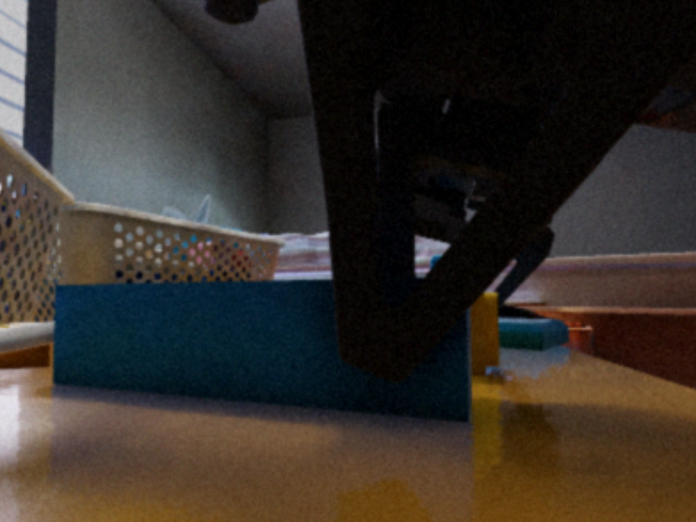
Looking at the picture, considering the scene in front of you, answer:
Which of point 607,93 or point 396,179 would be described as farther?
point 396,179

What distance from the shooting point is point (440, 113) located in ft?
0.441

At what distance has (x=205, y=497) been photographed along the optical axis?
56mm

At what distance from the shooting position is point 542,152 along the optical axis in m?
0.069

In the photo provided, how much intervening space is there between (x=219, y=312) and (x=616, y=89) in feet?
0.324

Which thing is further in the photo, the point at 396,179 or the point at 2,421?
the point at 396,179

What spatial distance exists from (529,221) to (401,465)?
46 millimetres

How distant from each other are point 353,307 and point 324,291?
20mm

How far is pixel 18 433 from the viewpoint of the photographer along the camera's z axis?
0.273 ft

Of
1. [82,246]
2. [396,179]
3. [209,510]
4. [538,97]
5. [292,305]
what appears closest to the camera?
[209,510]

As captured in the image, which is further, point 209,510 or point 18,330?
point 18,330

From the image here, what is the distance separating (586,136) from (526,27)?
2.1 centimetres

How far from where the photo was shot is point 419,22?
0.254ft

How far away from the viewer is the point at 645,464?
2.75 inches

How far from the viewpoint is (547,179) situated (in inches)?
2.73

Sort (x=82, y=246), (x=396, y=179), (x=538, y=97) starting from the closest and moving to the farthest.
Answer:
1. (x=538, y=97)
2. (x=396, y=179)
3. (x=82, y=246)

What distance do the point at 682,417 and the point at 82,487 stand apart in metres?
0.123

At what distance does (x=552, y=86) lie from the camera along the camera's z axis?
0.234ft

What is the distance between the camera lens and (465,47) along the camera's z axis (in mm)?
75

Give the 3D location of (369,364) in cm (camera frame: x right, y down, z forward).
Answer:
(0.4, 2.2, 8.6)

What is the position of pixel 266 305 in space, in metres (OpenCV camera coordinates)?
(-0.022, 0.012, 0.110)

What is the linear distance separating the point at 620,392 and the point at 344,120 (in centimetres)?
11.2

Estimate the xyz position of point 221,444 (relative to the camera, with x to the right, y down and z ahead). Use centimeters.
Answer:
(-2.4, 3.5, 7.8)
